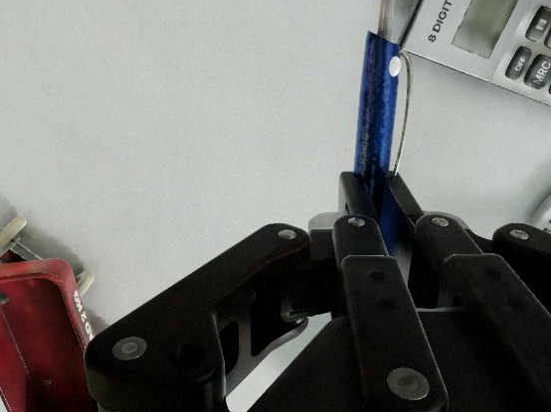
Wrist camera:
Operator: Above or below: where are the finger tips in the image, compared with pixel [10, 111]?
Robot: below
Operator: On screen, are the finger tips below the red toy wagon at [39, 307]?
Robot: no
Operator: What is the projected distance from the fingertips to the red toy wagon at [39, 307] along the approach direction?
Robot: approx. 5.1 centimetres
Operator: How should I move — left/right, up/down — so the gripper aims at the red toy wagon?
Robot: left by 15.0 centimetres, down by 8.2 centimetres
